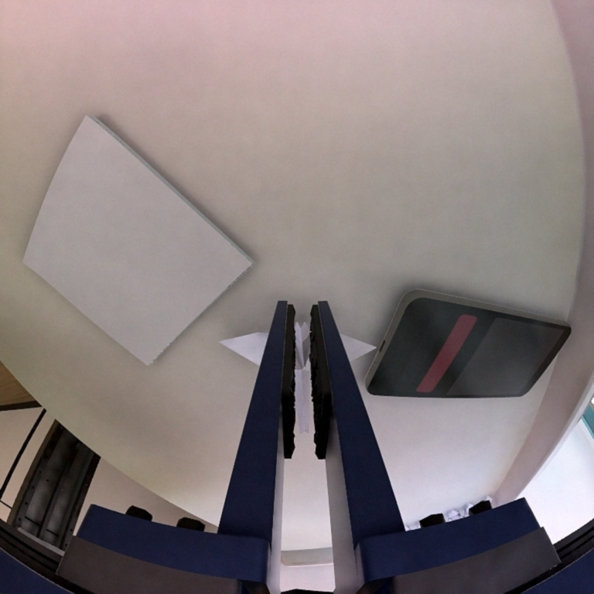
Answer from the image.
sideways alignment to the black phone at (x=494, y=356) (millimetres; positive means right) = 126
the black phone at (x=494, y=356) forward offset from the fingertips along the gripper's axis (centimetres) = 3.3
